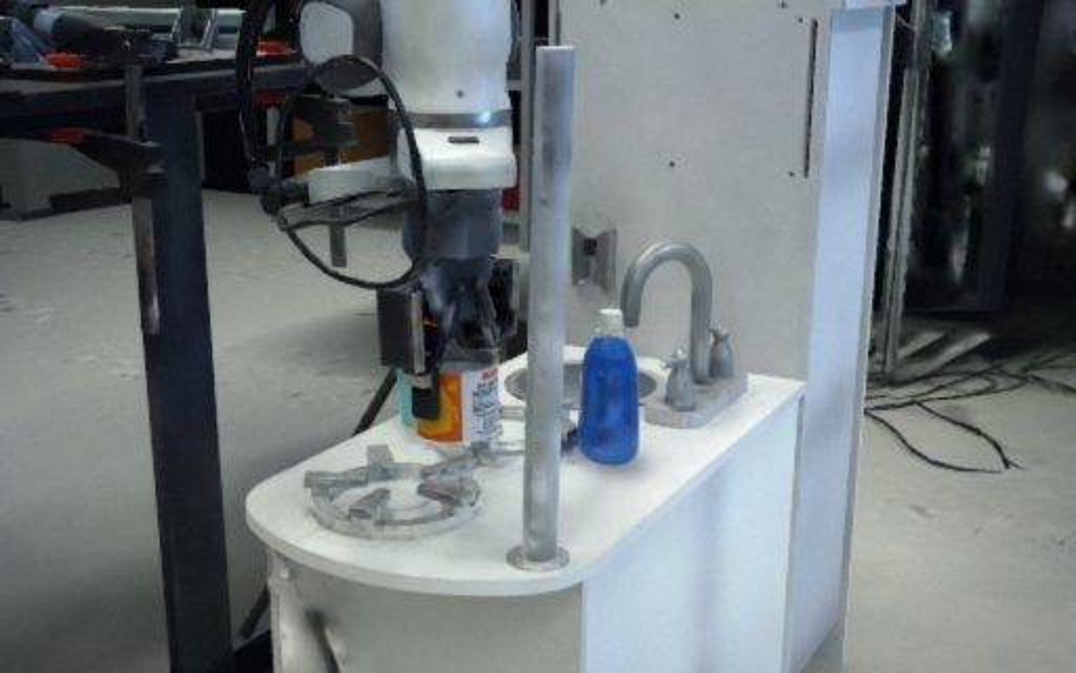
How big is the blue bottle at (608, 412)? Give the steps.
True size ≈ 10.9 cm
Edges: (608, 336), (608, 466)
Apparent size = 466 - 336 = 130 px
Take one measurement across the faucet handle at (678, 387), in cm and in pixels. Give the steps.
True size ≈ 5.1 cm
Edges: (674, 353), (681, 407)
Apparent size = √((681 - 674)² + (407 - 353)²) = 54 px
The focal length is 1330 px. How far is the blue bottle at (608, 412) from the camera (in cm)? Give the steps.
Depth = focal length × true size / apparent size = 1330 × 10.9 / 130 = 111.5 cm
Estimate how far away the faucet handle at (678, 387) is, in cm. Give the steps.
Depth = focal length × true size / apparent size = 1330 × 5.1 / 54 = 125.6 cm
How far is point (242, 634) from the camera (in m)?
1.739
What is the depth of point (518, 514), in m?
1.022
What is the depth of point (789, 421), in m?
1.351
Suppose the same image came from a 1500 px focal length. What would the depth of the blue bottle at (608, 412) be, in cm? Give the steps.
Depth = focal length × true size / apparent size = 1500 × 10.9 / 130 = 125.8 cm
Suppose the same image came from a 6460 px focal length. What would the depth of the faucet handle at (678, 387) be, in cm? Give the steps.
Depth = focal length × true size / apparent size = 6460 × 5.1 / 54 = 610.1 cm
